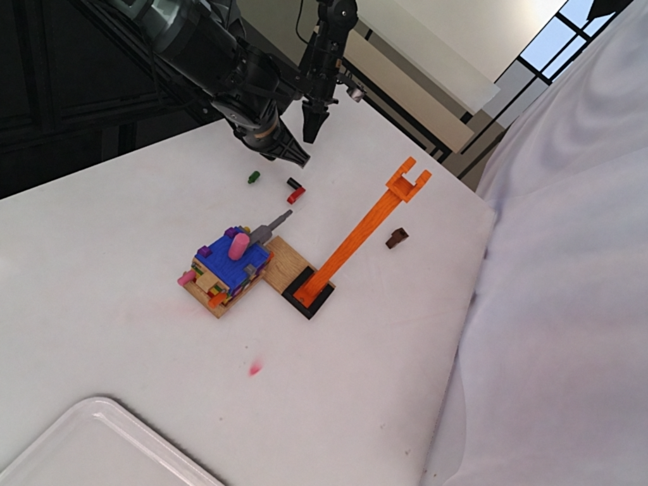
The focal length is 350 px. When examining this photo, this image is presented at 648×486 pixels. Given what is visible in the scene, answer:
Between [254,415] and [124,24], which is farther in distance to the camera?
[124,24]

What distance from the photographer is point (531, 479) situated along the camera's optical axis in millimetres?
281

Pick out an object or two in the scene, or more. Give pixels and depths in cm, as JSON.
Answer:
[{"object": "blue block", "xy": [229, 270], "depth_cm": 47.4}, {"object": "post", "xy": [318, 283], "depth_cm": 56.3}]

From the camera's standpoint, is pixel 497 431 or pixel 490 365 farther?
pixel 490 365

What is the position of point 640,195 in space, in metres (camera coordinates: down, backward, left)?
(-0.068, -0.497, -0.454)

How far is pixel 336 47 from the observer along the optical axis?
624mm

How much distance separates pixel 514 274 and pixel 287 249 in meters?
0.423

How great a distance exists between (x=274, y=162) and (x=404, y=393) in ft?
1.761

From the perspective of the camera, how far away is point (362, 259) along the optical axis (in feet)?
2.385

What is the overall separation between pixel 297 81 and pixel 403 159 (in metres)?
0.664

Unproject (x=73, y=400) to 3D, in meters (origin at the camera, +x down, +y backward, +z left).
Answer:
(0.173, -0.381, 0.276)

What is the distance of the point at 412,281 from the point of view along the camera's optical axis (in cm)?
75.7

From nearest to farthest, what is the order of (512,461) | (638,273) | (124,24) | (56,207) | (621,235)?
1. (512,461)
2. (638,273)
3. (621,235)
4. (56,207)
5. (124,24)

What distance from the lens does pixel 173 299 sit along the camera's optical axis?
496 millimetres

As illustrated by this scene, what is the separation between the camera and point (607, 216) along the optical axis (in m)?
0.526

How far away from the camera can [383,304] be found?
2.230 ft

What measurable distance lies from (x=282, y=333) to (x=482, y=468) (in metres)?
0.309

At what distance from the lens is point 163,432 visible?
402mm
